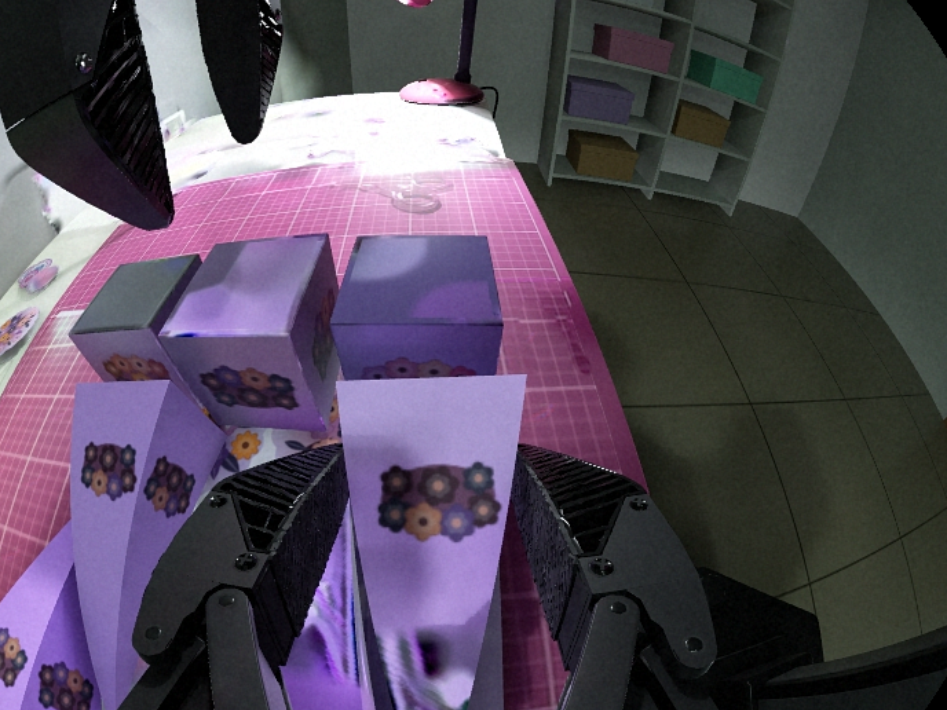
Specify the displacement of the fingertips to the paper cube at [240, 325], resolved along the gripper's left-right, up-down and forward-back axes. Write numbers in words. left seventy millimetres, up forty-four millimetres, forward eight millimetres
